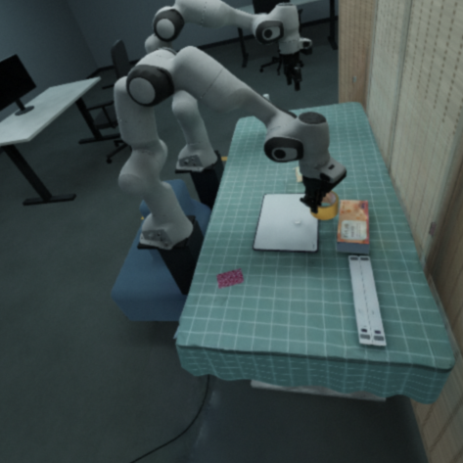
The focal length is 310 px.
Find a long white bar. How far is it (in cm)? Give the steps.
Position in the image: (360, 290)
Edge pixels: (354, 303), (377, 298)
Size in pixels = sqrt((377 - 354)**2 + (303 - 298)**2) = 24 px
Real size ~ 6.4 cm
Distance from the camera = focal length * real size / size in pixels = 310 * 6.4 / 24 = 82.7 cm
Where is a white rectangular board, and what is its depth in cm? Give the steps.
Position in the image: (273, 208)
Edge pixels: (258, 221), (319, 223)
Size in pixels = sqrt((319 - 258)**2 + (223 - 221)**2) = 61 px
Real size ~ 22.3 cm
Distance from the camera = focal length * real size / size in pixels = 310 * 22.3 / 61 = 113.3 cm
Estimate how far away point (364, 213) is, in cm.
104.4
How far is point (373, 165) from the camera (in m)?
1.295
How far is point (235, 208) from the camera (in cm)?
128.4
